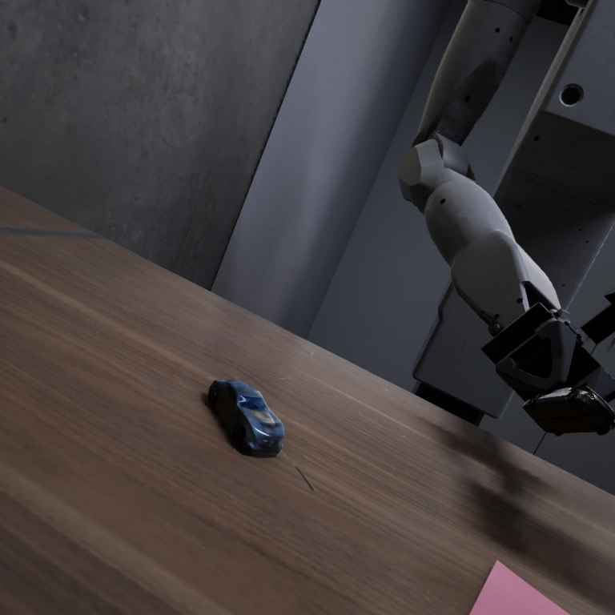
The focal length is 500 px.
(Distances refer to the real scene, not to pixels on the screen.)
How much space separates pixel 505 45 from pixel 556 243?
342mm

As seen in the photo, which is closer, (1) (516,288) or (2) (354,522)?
(2) (354,522)

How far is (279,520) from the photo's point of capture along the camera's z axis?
0.242m

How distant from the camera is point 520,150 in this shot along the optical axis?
2.572 ft

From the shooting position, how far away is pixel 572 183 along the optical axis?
77.8 cm

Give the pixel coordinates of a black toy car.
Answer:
(571, 409)

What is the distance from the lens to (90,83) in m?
0.794

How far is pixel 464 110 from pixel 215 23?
0.537 m

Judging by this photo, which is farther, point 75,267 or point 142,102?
point 142,102

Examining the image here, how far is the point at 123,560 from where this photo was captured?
0.599ft

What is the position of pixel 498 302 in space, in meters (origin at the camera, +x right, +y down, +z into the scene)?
(0.218, -0.006, 0.565)

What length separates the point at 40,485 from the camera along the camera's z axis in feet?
0.656

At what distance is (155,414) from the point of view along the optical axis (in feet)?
0.940

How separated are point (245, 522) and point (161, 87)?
3.024 feet

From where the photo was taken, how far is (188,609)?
0.174 meters

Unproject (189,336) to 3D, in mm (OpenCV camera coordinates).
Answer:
(-102, 25, 427)

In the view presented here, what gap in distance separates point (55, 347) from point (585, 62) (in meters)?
0.783

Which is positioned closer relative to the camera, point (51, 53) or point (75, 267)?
point (75, 267)
